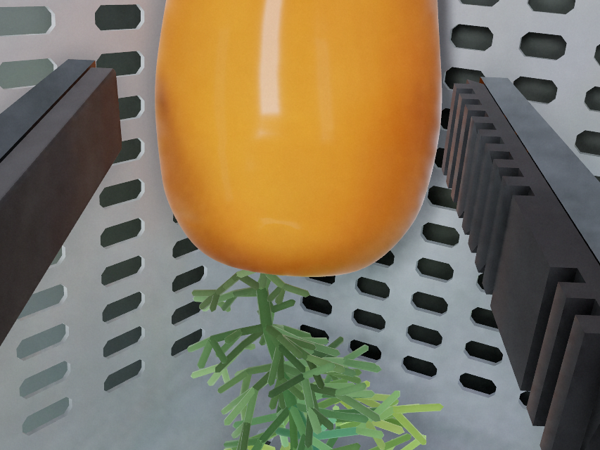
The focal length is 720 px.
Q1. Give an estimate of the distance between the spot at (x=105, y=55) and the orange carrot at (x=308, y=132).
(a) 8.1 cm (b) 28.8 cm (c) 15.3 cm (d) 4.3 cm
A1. a

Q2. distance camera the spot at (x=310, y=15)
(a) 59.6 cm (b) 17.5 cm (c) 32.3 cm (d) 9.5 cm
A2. d

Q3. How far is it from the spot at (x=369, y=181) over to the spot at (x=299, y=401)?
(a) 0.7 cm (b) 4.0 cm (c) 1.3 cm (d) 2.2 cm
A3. b

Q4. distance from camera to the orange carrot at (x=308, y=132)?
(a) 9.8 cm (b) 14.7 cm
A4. a

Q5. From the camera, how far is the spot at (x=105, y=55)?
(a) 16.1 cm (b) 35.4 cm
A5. a

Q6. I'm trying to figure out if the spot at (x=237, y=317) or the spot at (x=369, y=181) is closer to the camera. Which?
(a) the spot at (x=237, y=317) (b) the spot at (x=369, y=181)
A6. b

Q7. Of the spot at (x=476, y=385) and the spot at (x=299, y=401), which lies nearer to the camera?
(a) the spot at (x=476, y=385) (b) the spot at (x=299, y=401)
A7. b

